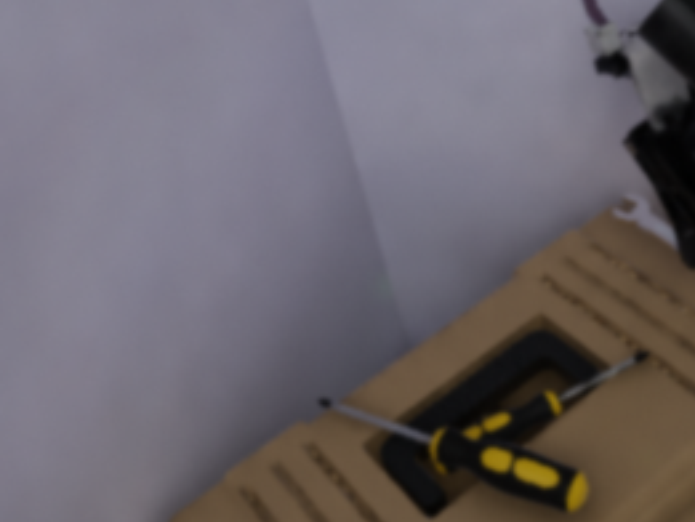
1. The black yellow screwdriver at x=507, y=419 — depth (cm)?
68 cm
2. Can you tell me whether pixel x=411, y=443 or pixel x=438, y=312 is closer to the camera?
pixel x=411, y=443
3. Depth estimate for pixel x=118, y=432, please. I need it in cm.
66 cm
